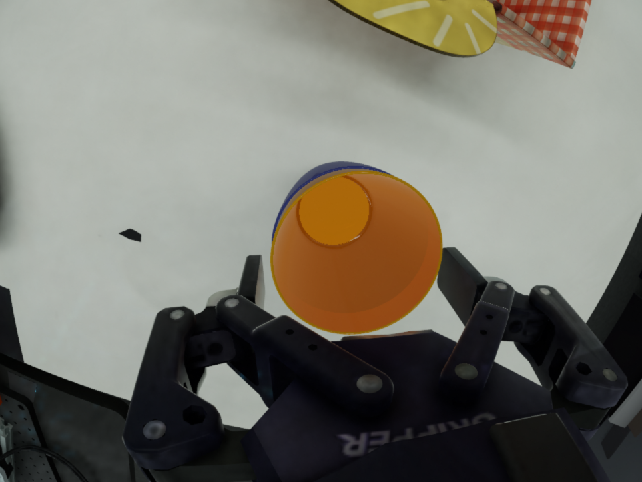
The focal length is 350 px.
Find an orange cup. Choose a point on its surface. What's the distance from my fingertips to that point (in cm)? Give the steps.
Where the fingertips would meet: pixel (349, 256), depth ≈ 17.4 cm
Orange cup: pixel (344, 245), depth ≈ 22.9 cm
Forward = object depth − fingertip depth = 22.9 − 17.4 = 5.5 cm
Right of the fingertips ≈ 0.7 cm
Down from the fingertips ≈ -0.7 cm
Distance = √(forward² + right² + down²) = √(5.5² + 0.7² + (-0.7)²) = 5.6 cm
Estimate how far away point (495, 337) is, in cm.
8.5
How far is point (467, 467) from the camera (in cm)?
3.7
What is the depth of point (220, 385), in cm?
31.8
